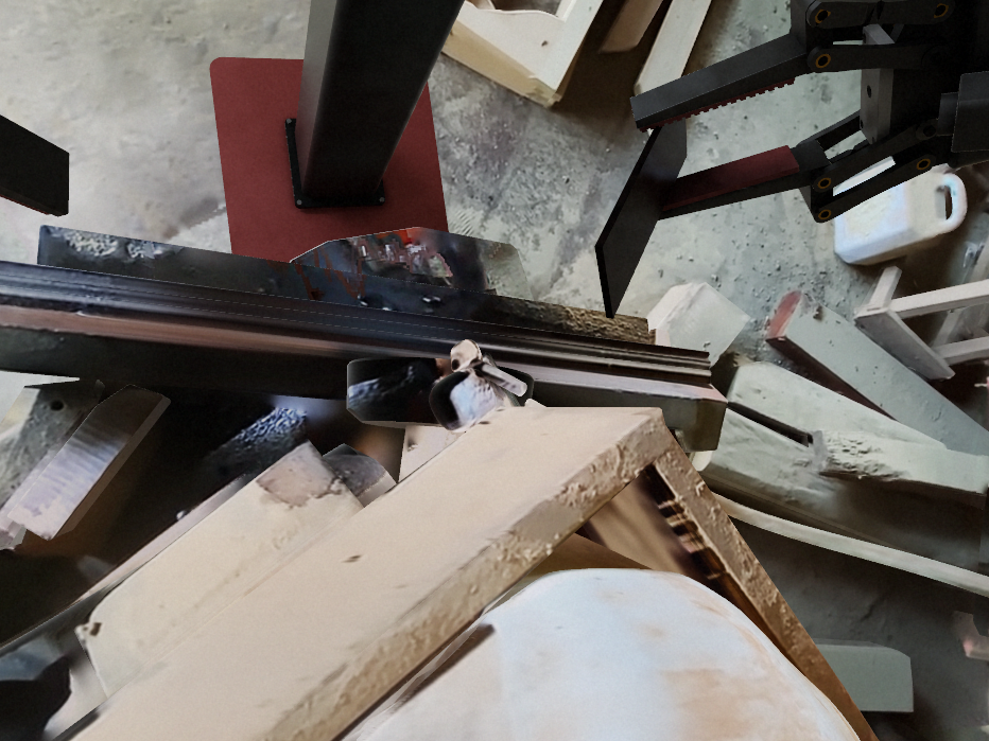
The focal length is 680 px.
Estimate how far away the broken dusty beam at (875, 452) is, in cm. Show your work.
Actual span ≈ 68.5 cm
Edge pixels: (721, 386), (976, 495)
Apparent span = √((976 - 721)² + (495 - 386)²) = 277 px
Depth = focal length · actual span / apparent span = 680 · 68.5 / 277 = 168.2 cm
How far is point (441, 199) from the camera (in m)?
1.546
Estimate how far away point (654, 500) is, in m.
0.206
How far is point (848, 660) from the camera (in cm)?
169.3
